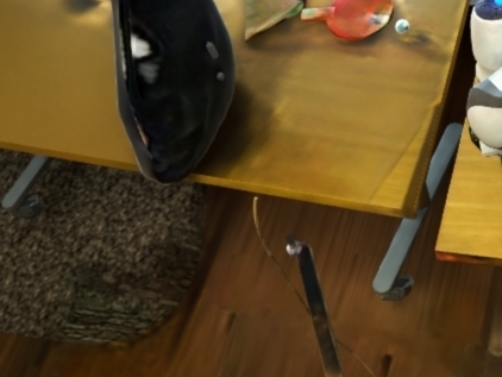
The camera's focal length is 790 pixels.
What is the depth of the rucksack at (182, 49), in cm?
141.3
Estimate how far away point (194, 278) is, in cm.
226.0
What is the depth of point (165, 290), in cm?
225.7
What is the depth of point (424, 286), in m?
2.090
